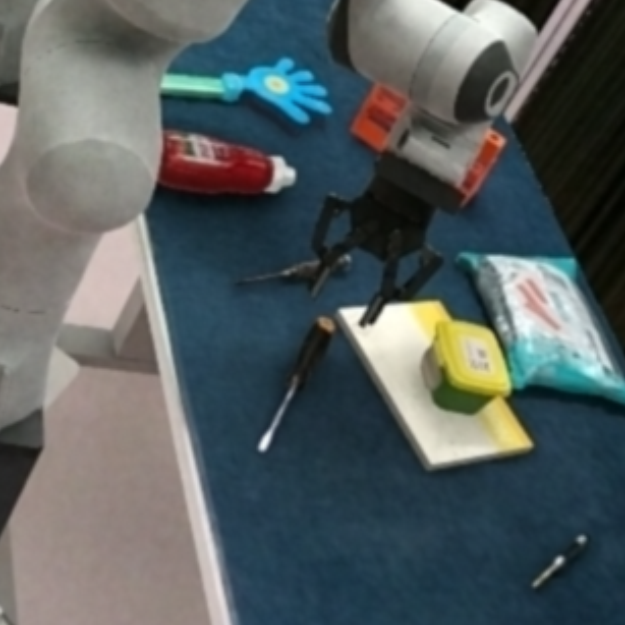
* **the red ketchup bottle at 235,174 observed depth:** 1.68 m
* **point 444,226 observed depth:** 1.85 m
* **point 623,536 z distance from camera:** 1.60 m
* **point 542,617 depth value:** 1.46 m
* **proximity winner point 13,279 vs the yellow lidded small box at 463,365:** point 13,279
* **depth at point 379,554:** 1.43 m
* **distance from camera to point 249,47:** 1.95 m
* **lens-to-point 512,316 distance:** 1.73 m
